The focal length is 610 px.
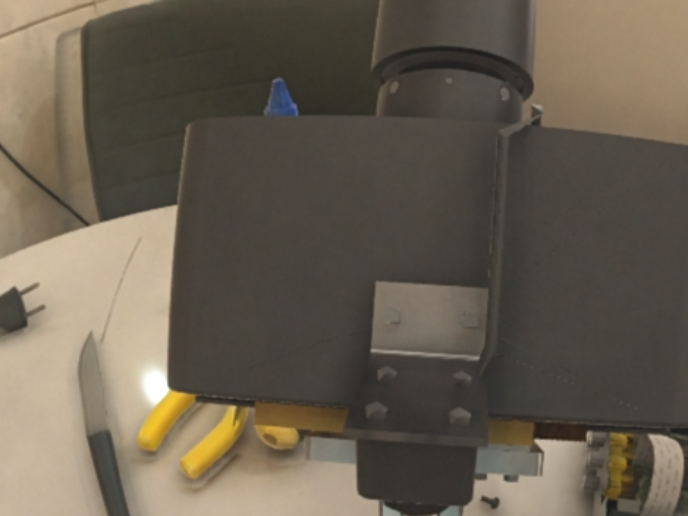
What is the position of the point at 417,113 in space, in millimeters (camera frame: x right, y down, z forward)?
(18, -38, 155)

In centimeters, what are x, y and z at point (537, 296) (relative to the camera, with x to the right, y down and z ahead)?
(4.6, 0.9, 13.9)

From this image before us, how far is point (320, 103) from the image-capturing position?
0.707m

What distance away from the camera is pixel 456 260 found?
0.144 metres

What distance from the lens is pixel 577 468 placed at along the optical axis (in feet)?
0.909

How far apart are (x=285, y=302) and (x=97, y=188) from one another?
27.50 inches

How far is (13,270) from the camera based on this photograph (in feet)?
1.615

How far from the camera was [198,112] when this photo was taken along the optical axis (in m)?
0.732

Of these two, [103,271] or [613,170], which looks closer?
[613,170]

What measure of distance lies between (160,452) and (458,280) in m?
0.232

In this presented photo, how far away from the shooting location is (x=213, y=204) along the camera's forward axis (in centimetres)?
15.8

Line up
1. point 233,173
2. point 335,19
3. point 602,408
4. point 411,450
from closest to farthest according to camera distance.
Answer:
point 411,450 → point 602,408 → point 233,173 → point 335,19

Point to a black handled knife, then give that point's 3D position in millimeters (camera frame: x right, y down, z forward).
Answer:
[97, 428], at (-144, 91, 322)

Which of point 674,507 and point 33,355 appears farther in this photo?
point 33,355

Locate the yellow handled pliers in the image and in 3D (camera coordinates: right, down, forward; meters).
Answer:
[217,449], at (-0.067, 0.095, 0.297)

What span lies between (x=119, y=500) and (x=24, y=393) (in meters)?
0.134

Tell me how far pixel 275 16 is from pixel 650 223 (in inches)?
25.32

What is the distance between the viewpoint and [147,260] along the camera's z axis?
47.8cm

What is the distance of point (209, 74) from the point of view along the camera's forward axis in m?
0.720
